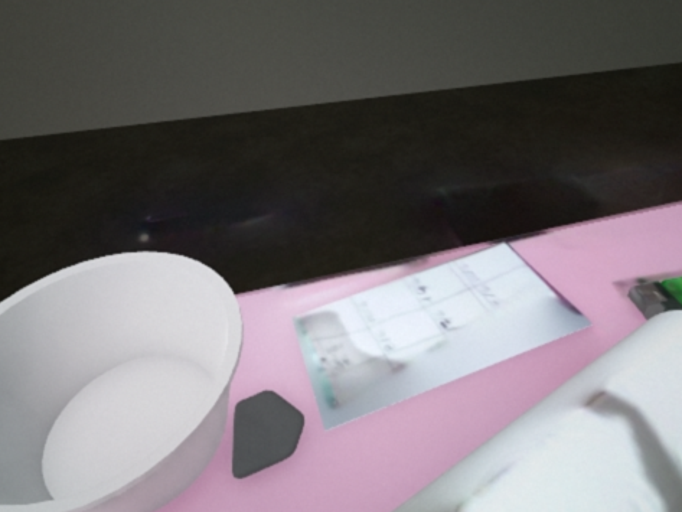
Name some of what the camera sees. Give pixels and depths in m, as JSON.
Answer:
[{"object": "printed paper sheet", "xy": [408, 346], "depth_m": 0.270}, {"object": "white tub", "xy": [136, 338], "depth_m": 0.277}, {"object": "flat dark grey polygon", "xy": [266, 426], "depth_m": 0.237}]

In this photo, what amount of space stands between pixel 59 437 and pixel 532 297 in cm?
25.8

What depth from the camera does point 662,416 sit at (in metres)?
0.159

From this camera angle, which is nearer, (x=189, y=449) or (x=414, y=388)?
(x=189, y=449)

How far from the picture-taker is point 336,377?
0.261 m

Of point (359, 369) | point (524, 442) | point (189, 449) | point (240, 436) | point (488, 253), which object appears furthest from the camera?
point (488, 253)

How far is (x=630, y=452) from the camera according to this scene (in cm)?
15.1

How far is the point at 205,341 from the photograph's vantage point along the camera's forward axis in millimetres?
262

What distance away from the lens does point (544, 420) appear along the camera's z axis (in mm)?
169

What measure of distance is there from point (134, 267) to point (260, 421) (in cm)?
10.1

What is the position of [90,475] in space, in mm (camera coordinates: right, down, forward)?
(-115, 100, 233)

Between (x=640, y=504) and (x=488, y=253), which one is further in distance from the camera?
(x=488, y=253)

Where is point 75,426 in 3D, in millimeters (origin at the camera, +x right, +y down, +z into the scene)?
(-132, 85, 253)

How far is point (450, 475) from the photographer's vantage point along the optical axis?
0.542 ft

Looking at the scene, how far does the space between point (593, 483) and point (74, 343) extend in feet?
0.798

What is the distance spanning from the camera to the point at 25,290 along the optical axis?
24.9 centimetres

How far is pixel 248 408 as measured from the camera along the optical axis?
0.807ft

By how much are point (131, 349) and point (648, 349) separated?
0.809 feet
